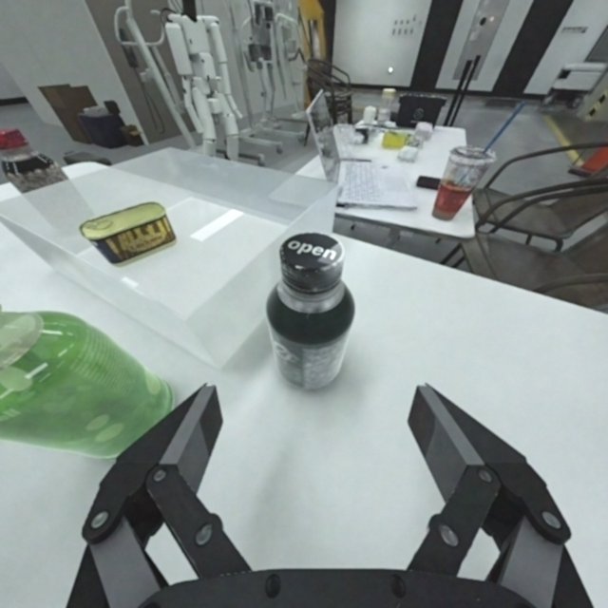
1. Along the approach direction, how far must the gripper still advance to reach the dark bottle located at (x=318, y=351)?
Approx. 0.7in.
2. Report the depth value at the rectangular can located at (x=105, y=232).
Approx. 11.3in.
3. I need to point straight at the dark bottle located at (x=318, y=351). How much left/right, how much up/down?
Right: 0.2in, then up: 0.2in.
4. The rectangular can sideways from the fingers: how far?
Left: 10.3in.
5. gripper to the surface at (x=524, y=384) move?? left right up down fwd back
Right: 8.1in, then down: 2.4in, then forward: 2.3in.
6. How far is the surface at (x=346, y=280) from where the picture was taken?
Approx. 12.0in.
